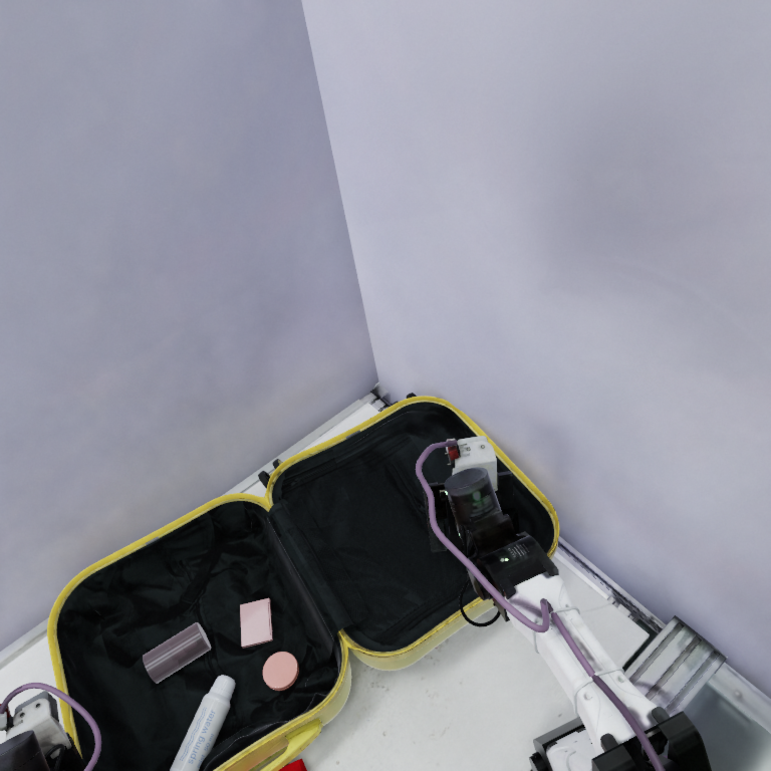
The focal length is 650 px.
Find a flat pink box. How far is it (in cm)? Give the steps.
Pixel: (253, 623)
Edges: (254, 601), (257, 644)
Span in pixels = sqrt((257 - 254)^2 + (644 - 601)^2) = 43 px
Real span: about 7.3 cm
Distance = focal length * real span / span in pixels = 650 * 7.3 / 43 = 110.3 cm
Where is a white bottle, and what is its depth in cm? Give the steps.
Pixel: (218, 712)
Edges: (188, 729), (215, 741)
Span in pixels = sqrt((215 - 188)^2 + (741 - 729)^2) = 30 px
Real span: about 4.3 cm
Distance = focal length * real span / span in pixels = 650 * 4.3 / 30 = 93.2 cm
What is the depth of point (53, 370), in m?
0.939
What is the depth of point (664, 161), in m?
0.607
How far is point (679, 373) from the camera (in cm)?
74.5
